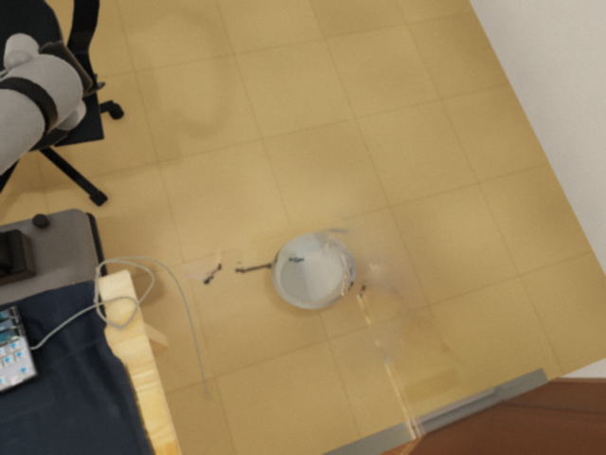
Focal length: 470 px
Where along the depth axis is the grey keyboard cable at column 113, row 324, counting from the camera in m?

0.84

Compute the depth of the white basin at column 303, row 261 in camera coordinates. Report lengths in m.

1.70

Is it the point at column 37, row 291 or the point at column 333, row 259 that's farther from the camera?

point at column 333, row 259

